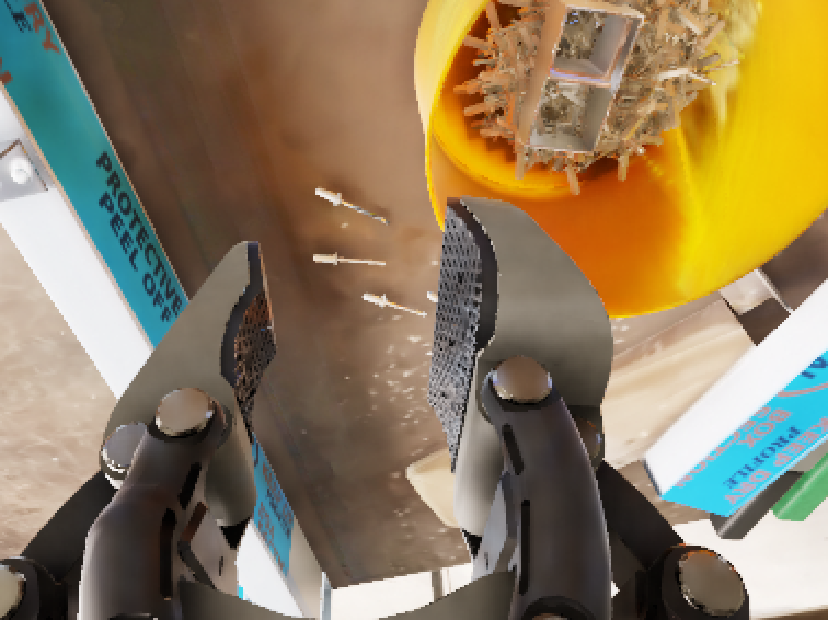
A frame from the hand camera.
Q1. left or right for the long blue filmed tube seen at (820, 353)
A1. Right.

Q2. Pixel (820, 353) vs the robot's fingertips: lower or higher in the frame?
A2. Lower.

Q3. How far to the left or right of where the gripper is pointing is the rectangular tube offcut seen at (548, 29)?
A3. 6 centimeters right.

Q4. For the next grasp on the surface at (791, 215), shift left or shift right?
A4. Right.

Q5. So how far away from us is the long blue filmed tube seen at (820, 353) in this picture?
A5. 26 centimeters.

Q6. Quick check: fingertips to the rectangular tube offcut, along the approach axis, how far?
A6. 10 centimeters.

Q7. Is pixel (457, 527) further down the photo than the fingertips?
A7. Yes.

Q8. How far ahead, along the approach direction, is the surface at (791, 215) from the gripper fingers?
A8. 4 centimeters.

